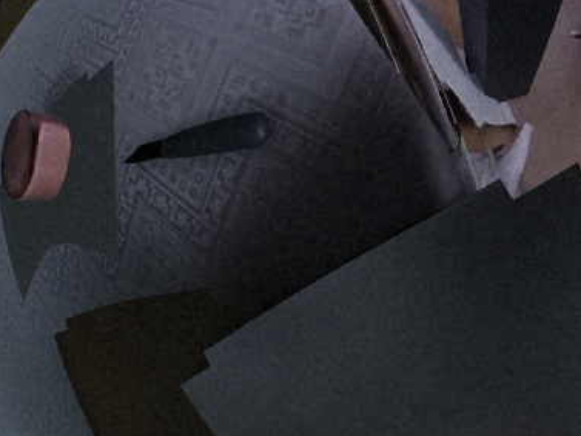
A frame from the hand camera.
[request] So which is further, the pink round tin at column 54, row 142 or the grey handled knife at column 250, row 137?
[reply] The pink round tin.
[request] At what distance from the camera does the grey curved flat panel at column 28, row 228 appear?
[reply] Roughly 361 mm.
[request] distance from camera to pixel column 449, row 407?
[reply] Roughly 170 mm.
